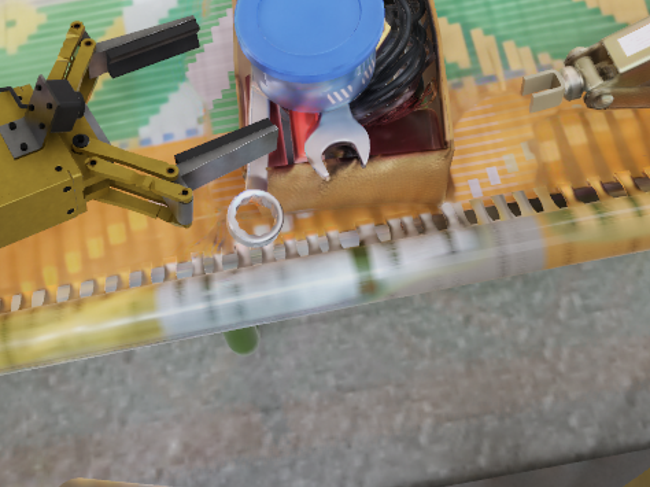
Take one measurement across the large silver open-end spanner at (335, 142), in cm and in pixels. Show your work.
Real size ≈ 4.5 cm
Edges: (305, 153), (367, 131)
Apparent size = √((367 - 305)² + (153 - 131)²) = 66 px
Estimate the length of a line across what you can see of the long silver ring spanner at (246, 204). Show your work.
Real size ≈ 3.3 cm
Edges: (227, 210), (275, 197)
Apparent size = √((275 - 227)² + (210 - 197)²) = 50 px
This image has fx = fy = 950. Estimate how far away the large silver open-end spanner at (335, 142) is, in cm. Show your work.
Depth = focal length · real size / apparent size = 950 · 4.5 / 66 = 64.8 cm
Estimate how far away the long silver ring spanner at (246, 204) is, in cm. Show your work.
Depth = focal length · real size / apparent size = 950 · 3.3 / 50 = 62.7 cm
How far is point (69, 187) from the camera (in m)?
0.565
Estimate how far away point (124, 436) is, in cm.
110.7
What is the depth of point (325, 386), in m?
1.114
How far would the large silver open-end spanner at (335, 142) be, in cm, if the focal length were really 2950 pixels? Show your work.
Depth = focal length · real size / apparent size = 2950 · 4.5 / 66 = 201.1 cm
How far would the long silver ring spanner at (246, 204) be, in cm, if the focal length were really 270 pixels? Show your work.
Depth = focal length · real size / apparent size = 270 · 3.3 / 50 = 17.8 cm
